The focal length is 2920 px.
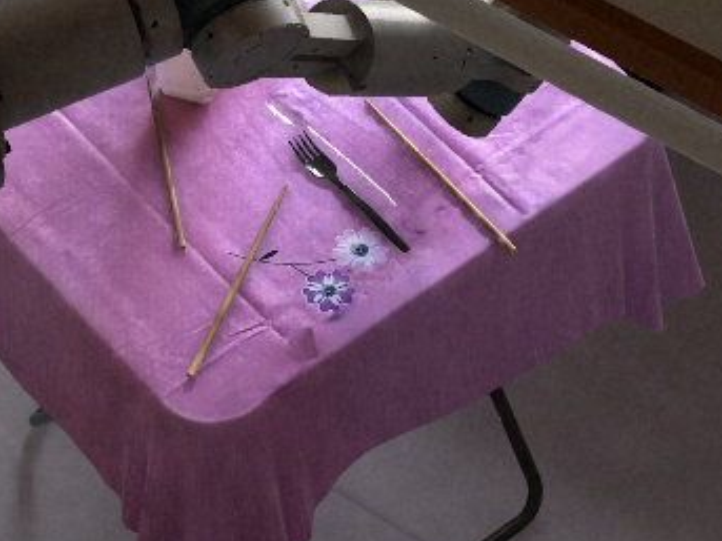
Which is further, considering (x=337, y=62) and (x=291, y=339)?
(x=291, y=339)

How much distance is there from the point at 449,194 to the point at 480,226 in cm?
5.0

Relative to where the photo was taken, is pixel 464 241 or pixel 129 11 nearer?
pixel 129 11

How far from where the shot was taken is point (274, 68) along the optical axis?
2.12 metres

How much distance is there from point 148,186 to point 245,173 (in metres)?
0.10

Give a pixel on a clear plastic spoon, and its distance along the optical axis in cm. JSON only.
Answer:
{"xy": [289, 112], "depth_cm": 301.0}

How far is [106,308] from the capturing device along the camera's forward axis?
2870mm

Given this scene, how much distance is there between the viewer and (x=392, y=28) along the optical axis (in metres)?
2.17

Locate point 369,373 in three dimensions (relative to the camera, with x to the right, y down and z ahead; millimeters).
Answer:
(8, 103, 2907)

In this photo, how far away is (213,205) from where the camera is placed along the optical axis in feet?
9.65

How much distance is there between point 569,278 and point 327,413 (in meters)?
0.31

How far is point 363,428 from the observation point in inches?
117.00

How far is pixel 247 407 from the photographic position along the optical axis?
280.1 centimetres

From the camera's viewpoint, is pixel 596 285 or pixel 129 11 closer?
pixel 129 11

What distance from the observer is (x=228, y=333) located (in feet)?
9.35

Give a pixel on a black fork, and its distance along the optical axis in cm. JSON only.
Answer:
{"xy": [327, 169], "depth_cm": 296.6}

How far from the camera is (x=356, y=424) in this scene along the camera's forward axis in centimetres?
295.7

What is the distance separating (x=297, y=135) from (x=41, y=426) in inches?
30.01

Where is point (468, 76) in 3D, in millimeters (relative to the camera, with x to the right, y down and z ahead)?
(83, -150, 2266)
